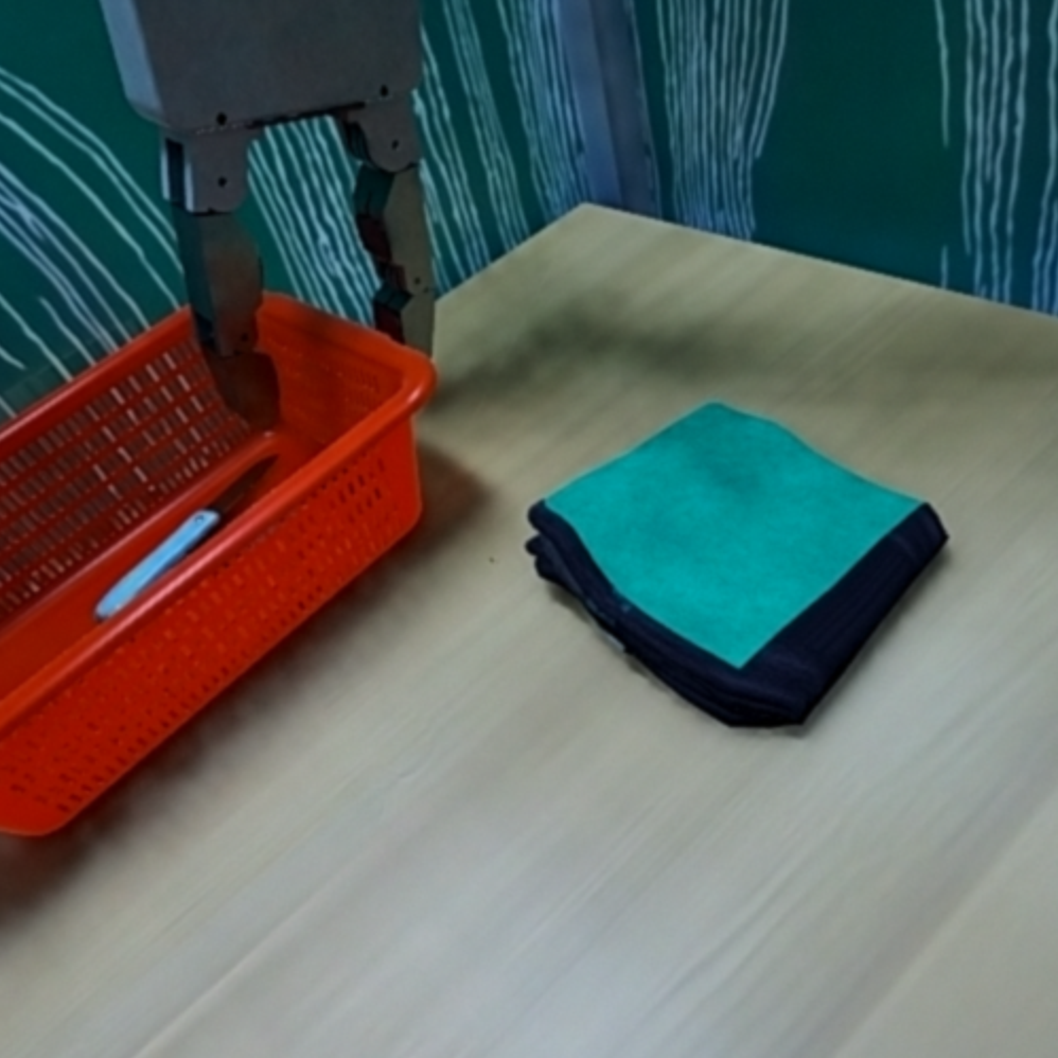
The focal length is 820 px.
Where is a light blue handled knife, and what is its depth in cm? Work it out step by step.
Position in the image: (198, 531)
Endpoints: (99, 616), (279, 453)
Span in pixels = sqrt((279 - 99)**2 + (616 - 453)**2) = 243 px
Physical span ~ 17.1 cm
Distance from the camera = focal length * physical span / span in pixels = 820 * 17.1 / 243 = 57.7 cm
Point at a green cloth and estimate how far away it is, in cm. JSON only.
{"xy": [770, 615], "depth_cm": 36.6}
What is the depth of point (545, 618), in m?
0.437
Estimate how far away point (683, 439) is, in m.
0.461
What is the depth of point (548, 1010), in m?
0.309
